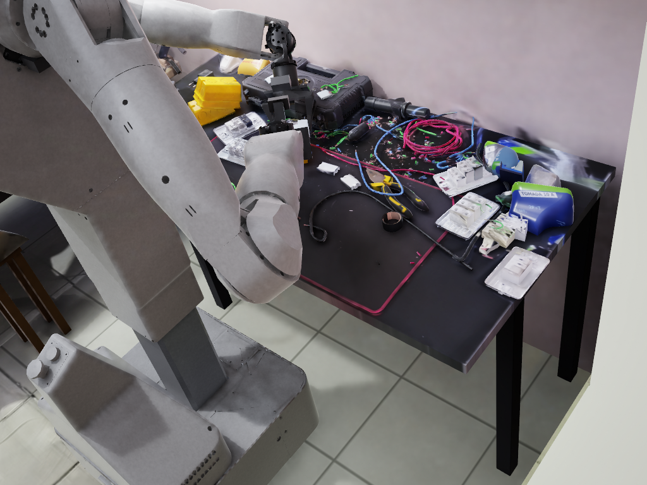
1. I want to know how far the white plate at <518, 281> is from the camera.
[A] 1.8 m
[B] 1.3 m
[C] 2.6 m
[B] 1.3 m
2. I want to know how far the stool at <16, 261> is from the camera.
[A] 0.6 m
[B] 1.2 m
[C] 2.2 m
[C] 2.2 m
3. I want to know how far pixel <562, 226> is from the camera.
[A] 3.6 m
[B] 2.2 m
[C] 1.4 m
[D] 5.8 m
[C] 1.4 m
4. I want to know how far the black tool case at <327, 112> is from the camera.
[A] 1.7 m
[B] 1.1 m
[A] 1.7 m
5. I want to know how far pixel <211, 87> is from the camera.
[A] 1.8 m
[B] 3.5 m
[A] 1.8 m
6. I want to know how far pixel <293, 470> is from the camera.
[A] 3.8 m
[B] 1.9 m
[B] 1.9 m
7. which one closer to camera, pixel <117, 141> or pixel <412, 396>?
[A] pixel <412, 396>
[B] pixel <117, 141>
[B] pixel <117, 141>
